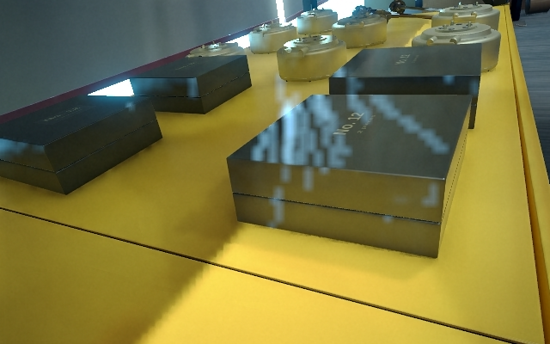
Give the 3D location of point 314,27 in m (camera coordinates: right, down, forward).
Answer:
(0.088, -0.323, 0.842)

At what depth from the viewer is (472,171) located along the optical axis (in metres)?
0.238

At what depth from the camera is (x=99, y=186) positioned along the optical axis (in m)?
0.297

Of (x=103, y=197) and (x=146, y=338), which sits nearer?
(x=146, y=338)

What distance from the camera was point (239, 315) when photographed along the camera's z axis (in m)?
0.162

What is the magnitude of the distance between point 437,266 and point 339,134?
0.277 feet

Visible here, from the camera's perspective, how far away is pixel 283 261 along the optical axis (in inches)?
7.42

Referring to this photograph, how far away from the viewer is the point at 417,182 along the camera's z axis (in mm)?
161

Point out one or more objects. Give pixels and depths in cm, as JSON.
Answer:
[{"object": "round disc", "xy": [308, 66], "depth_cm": 47.7}, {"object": "black box", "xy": [174, 92], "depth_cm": 43.4}]

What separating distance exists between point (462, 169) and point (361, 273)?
11.6 cm

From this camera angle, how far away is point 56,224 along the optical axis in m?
0.254

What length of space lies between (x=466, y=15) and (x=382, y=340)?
54.8 centimetres

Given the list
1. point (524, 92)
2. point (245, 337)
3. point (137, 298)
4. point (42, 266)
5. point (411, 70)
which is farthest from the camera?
point (524, 92)

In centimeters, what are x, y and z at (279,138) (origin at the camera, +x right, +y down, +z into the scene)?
(0.3, -1.9, 21.9)

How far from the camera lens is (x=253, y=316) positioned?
16.0cm

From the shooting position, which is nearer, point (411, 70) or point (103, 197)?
point (103, 197)

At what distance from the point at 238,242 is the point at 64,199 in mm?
160

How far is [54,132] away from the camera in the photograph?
0.297 m
